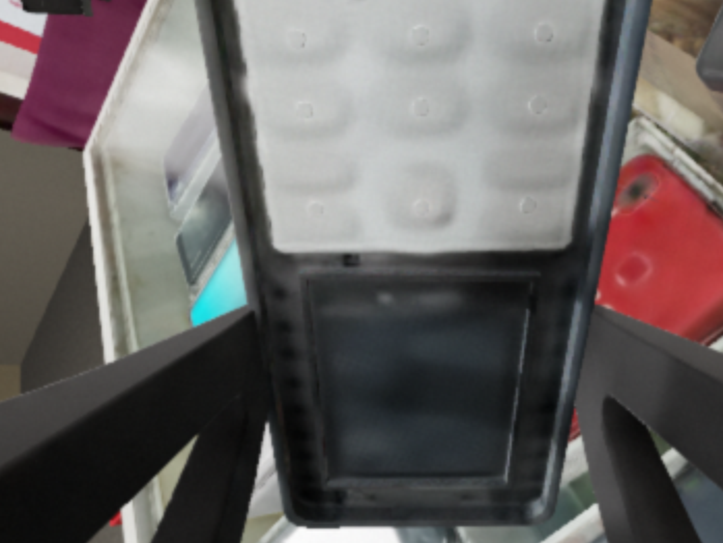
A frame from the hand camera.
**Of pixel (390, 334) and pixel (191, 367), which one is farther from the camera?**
Pixel (390, 334)

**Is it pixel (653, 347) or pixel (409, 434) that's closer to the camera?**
Pixel (653, 347)

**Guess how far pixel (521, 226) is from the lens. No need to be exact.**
0.07 meters

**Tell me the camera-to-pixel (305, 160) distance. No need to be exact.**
0.07 meters

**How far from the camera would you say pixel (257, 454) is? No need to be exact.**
0.08 meters

